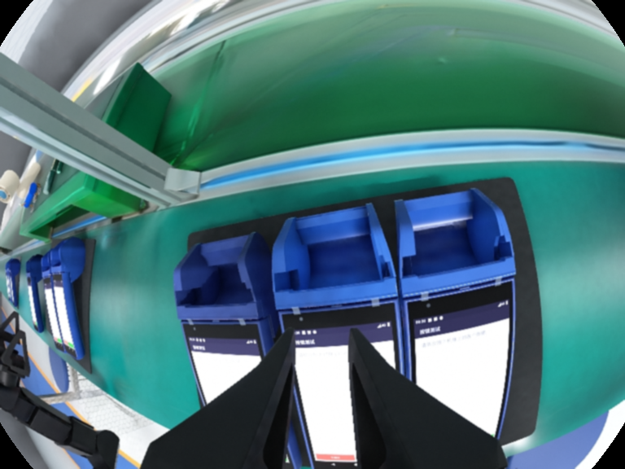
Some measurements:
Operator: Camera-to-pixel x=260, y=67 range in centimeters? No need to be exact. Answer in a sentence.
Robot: The z-distance from the camera to pixel x=260, y=67 is 32 cm.
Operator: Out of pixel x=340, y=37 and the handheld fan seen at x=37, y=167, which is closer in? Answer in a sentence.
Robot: Of the two, pixel x=340, y=37 and the handheld fan seen at x=37, y=167, the one nearest the camera is pixel x=340, y=37.
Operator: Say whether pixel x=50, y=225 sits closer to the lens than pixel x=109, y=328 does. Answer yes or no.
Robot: no
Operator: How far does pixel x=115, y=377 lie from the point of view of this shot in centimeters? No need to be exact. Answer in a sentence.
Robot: Pixel x=115, y=377 is at a depth of 27 cm.
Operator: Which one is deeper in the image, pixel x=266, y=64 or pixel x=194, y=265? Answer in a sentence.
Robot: Between pixel x=194, y=265 and pixel x=266, y=64, the greater distance from the camera belongs to pixel x=266, y=64.
